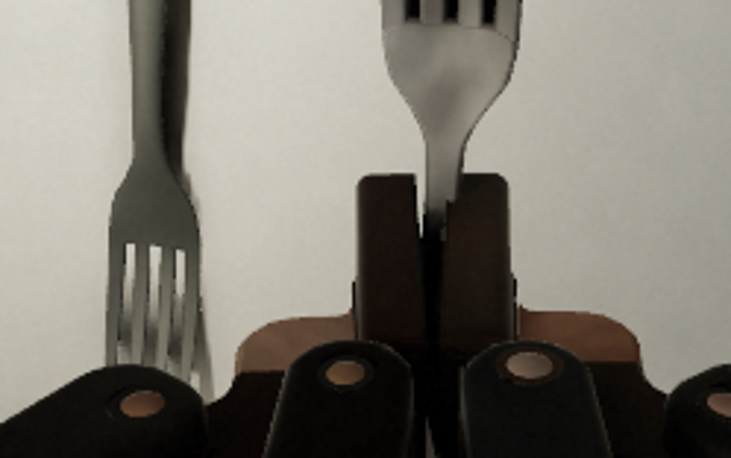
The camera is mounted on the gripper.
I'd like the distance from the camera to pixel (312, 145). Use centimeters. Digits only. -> 40.6
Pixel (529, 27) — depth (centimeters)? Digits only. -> 38.4
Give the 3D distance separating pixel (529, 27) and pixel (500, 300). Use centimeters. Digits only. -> 21.3
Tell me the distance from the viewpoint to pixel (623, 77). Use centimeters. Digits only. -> 38.6
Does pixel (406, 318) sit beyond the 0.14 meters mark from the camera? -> yep
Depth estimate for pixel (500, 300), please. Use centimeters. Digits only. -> 17.8
